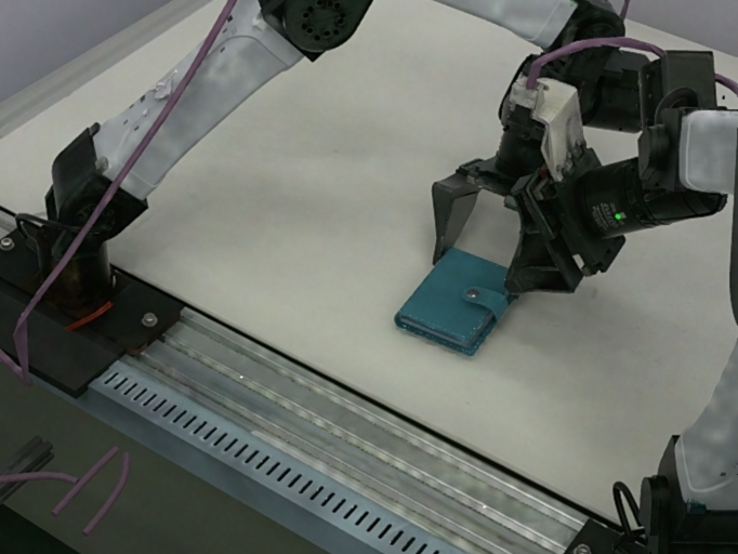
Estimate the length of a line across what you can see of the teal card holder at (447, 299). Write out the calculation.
True span ≈ 7.8 cm
Opposite edges: (425, 277), (493, 327)
Span in pixels = sqrt((493 - 425)^2 + (327 - 277)^2) = 84 px
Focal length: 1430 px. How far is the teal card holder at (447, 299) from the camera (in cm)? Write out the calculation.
Distance = focal length * true span / span in pixels = 1430 * 7.8 / 84 = 132.8 cm
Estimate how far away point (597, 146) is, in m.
1.520
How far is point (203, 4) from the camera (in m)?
1.719
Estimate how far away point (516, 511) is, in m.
1.147
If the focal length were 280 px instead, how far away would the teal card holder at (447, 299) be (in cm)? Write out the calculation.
Distance = focal length * true span / span in pixels = 280 * 7.8 / 84 = 26.0 cm
